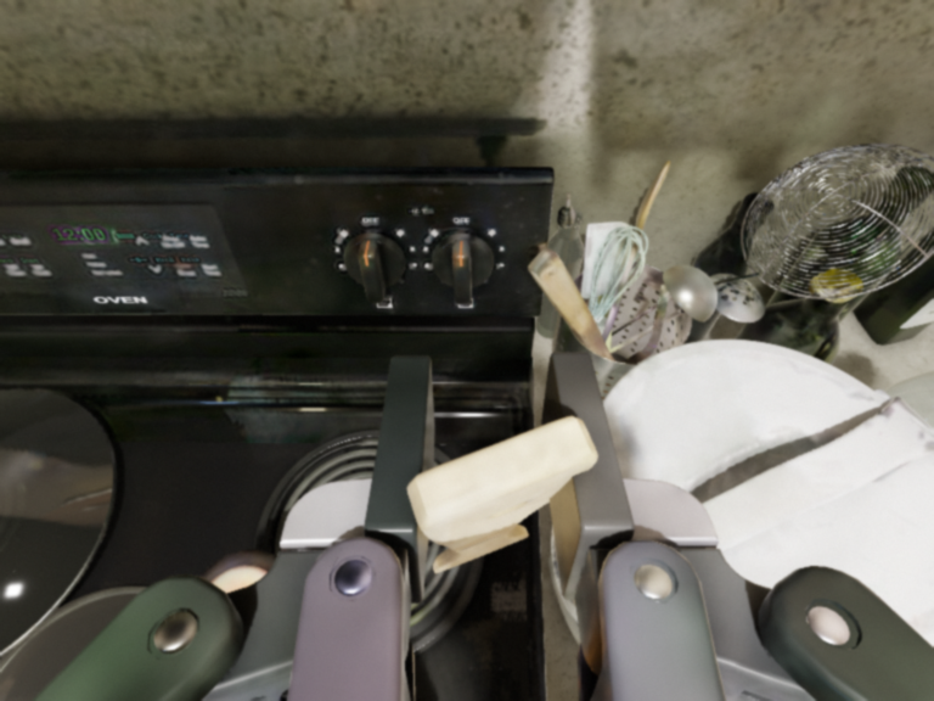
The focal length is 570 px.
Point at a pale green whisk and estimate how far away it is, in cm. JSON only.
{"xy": [600, 310], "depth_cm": 57.7}
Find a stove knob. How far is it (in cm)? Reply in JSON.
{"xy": [467, 263], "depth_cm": 44.0}
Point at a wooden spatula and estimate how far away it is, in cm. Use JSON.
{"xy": [517, 482], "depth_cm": 7.3}
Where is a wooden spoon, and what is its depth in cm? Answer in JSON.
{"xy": [642, 213], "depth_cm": 52.0}
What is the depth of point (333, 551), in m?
0.07
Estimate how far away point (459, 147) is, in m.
0.53
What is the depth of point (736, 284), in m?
0.53
